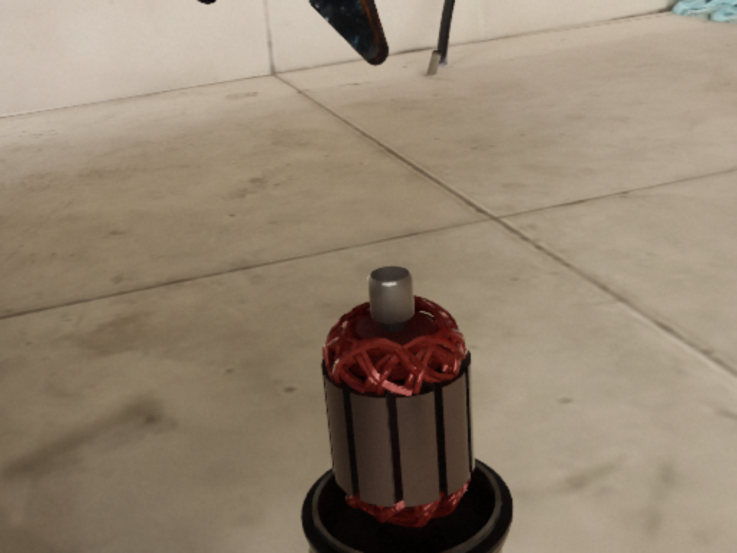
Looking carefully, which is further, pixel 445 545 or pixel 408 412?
pixel 445 545

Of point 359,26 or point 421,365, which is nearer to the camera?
point 421,365

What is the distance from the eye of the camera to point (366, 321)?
25.3cm

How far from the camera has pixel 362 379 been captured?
24.1 centimetres

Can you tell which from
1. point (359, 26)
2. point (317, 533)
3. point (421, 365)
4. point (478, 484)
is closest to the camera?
point (421, 365)

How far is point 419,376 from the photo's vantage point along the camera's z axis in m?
0.235

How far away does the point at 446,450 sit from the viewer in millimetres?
246

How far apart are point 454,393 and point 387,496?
1.29 inches

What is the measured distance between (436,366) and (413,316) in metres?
0.017

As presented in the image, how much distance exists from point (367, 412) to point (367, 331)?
2.2 centimetres

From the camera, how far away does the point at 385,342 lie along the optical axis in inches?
9.28

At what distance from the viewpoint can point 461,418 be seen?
0.247 meters

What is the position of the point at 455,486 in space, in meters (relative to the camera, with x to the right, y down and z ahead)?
(0.023, 0.056, 0.252)

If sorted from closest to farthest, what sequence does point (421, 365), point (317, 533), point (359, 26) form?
point (421, 365), point (317, 533), point (359, 26)

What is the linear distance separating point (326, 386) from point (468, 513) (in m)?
0.063

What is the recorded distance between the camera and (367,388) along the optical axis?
0.238 meters

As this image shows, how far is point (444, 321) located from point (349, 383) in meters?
0.031

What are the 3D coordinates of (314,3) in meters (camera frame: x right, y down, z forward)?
(-0.018, -0.093, 0.323)

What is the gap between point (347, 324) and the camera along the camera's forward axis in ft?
0.816

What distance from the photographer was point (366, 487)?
24.9cm

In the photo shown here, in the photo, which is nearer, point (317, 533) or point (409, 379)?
point (409, 379)

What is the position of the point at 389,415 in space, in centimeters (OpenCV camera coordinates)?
(0.5, 3.5, 24.1)
